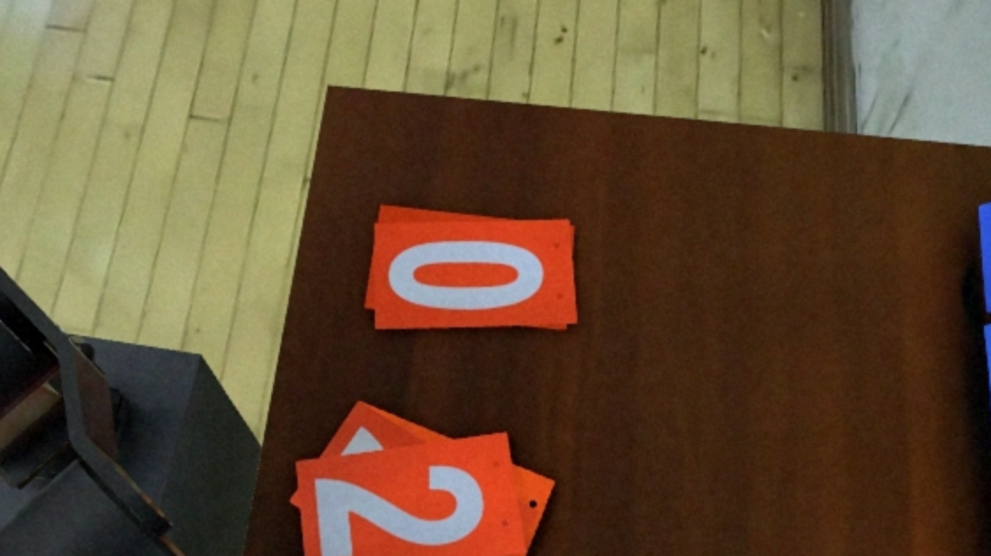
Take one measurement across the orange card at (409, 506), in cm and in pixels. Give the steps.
True span ≈ 13.8 cm
Endpoints: (301, 522), (515, 492)
Span in the image = √((515 − 301)² + (522 − 492)²) = 216 px
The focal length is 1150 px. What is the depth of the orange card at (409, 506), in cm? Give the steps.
Distance from the camera = focal length × true span ÷ span in the image = 1150 × 13.8 ÷ 216 = 73.5 cm
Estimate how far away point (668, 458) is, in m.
0.76
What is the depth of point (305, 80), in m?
1.75
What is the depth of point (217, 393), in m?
0.84
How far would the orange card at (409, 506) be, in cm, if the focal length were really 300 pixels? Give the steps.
Distance from the camera = focal length × true span ÷ span in the image = 300 × 13.8 ÷ 216 = 19.2 cm
